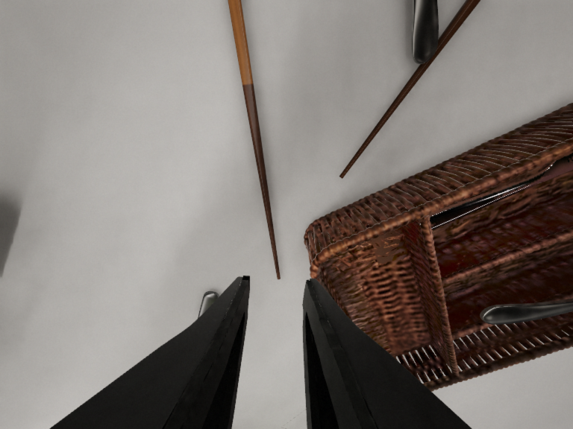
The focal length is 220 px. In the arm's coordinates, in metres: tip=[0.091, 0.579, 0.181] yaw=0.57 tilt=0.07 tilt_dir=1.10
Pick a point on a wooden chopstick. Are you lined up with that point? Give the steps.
Wooden chopstick: at (239, 41)
Going straight down, the gripper lands at: (273, 202)
Offset right in the image ≈ -0.026 m
Offset up in the image ≈ 0.108 m
Image right, in the arm's axes = (cos(yaw), sin(yaw)) = (cos(0.57), sin(0.57)) = (0.842, 0.540)
Image up, in the arm's axes = (-sin(yaw), cos(yaw)) = (-0.540, 0.842)
Move = offset right * image right + offset up * image up = -0.026 * (0.842, 0.540) + 0.108 * (-0.540, 0.842) = (-0.080, 0.077) m
New position = tip + move = (0.091, 0.579) + (-0.080, 0.077) = (0.011, 0.656) m
Distance to move = sqrt((-0.080)^2 + 0.077^2) = 0.111 m
Lined up (within 0.02 m)? 0.111 >= 0.02, so no
